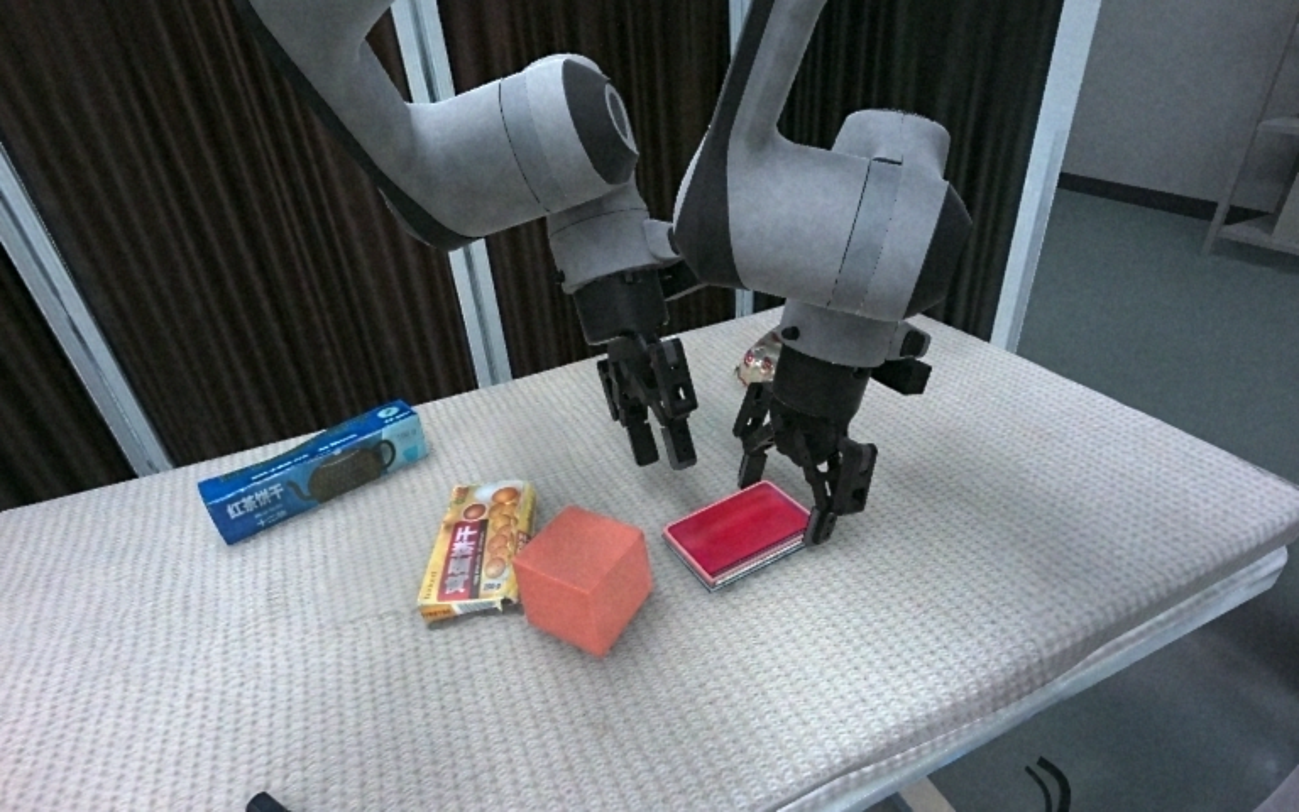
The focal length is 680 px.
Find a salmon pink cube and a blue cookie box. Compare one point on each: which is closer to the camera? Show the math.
Salmon pink cube: at (601, 557), depth ≈ 49.9 cm
Blue cookie box: at (345, 450), depth ≈ 68.8 cm
Compare the depths: 49.9 < 68.8
Closer to the camera: salmon pink cube
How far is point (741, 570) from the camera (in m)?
0.56
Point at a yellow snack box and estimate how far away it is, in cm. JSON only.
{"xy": [454, 577], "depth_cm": 56.5}
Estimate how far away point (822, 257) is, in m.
0.41
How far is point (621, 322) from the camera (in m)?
0.55
